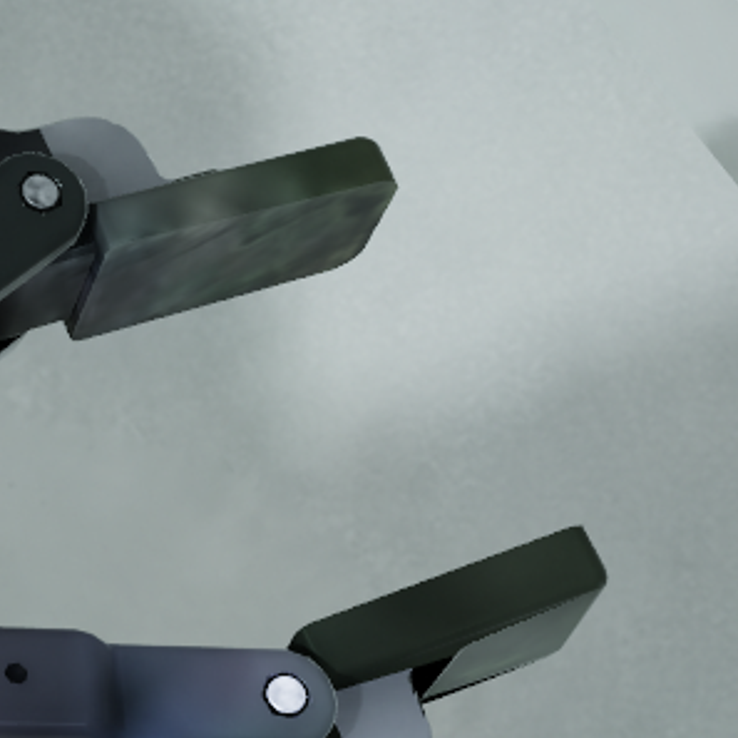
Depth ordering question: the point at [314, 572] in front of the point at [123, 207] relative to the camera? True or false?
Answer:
false
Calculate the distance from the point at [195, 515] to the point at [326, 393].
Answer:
5 cm
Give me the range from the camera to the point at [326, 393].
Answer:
123 cm
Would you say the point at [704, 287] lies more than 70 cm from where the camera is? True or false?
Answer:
true
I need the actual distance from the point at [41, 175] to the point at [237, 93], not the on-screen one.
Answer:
74 cm
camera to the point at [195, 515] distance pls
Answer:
122 cm
